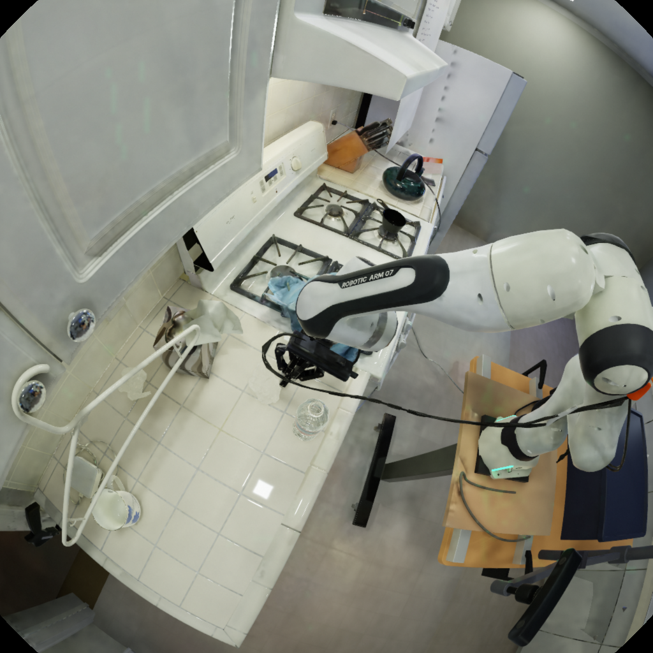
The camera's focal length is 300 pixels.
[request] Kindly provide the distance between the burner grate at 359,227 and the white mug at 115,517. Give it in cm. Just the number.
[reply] 116.6
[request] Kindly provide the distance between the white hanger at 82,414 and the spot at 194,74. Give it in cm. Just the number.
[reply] 35.6
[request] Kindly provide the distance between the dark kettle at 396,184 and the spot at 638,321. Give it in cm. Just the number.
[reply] 114.1
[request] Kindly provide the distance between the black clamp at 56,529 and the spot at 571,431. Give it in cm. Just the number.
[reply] 120.4
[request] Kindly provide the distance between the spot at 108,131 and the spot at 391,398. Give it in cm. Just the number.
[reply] 177.0
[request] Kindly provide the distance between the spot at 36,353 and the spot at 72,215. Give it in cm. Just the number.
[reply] 11.9
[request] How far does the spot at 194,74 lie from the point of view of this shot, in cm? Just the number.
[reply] 18.4
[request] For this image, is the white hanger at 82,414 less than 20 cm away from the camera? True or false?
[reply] False
